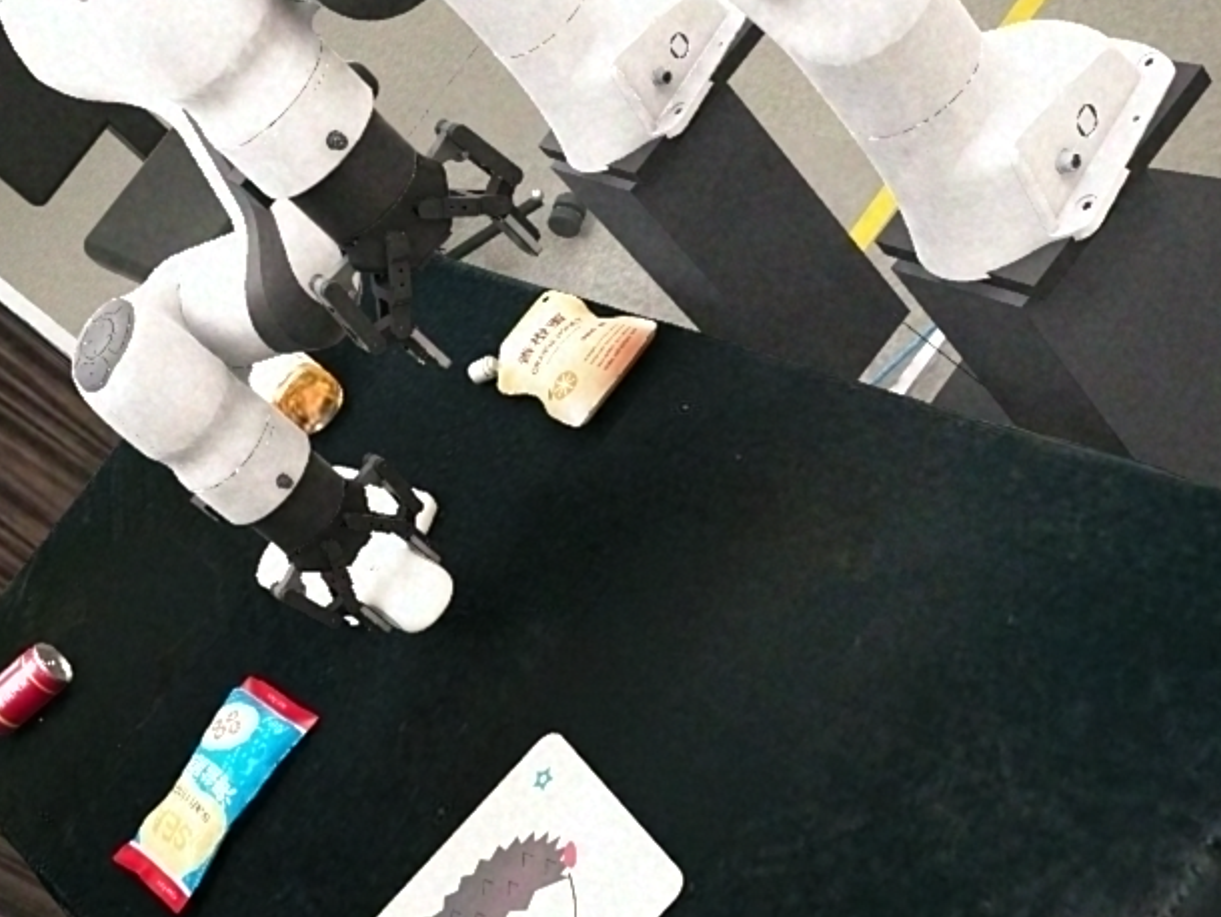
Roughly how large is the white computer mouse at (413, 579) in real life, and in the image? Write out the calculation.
Physical span ≈ 5.9 cm
Edges: (384, 618), (429, 558)
Span in pixels = √((429 - 384)² + (618 - 558)²) = 75 px
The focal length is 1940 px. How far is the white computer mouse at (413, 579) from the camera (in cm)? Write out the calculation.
Depth = focal length × physical span / span in pixels = 1940 × 5.9 / 75 = 152.6 cm
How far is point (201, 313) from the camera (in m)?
1.398
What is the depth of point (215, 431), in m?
1.390
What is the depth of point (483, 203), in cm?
120.3
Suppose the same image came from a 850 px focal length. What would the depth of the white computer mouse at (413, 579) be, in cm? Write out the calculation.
Depth = focal length × physical span / span in pixels = 850 × 5.9 / 75 = 66.9 cm
